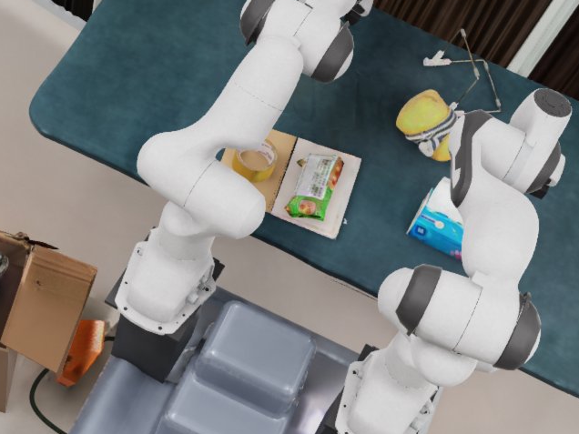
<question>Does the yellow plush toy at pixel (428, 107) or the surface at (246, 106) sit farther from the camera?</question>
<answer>yellow plush toy at pixel (428, 107)</answer>
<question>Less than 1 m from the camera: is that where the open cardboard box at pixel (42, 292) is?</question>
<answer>No.</answer>
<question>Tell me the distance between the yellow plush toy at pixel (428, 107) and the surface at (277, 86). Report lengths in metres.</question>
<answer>0.68</answer>
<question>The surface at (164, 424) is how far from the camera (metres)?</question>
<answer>2.42</answer>
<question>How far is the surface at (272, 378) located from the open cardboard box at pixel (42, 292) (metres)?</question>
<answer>0.68</answer>
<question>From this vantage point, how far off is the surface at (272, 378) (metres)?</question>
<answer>2.37</answer>
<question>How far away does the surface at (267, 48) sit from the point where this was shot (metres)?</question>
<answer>2.10</answer>
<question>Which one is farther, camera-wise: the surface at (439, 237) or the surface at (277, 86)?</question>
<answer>surface at (439, 237)</answer>
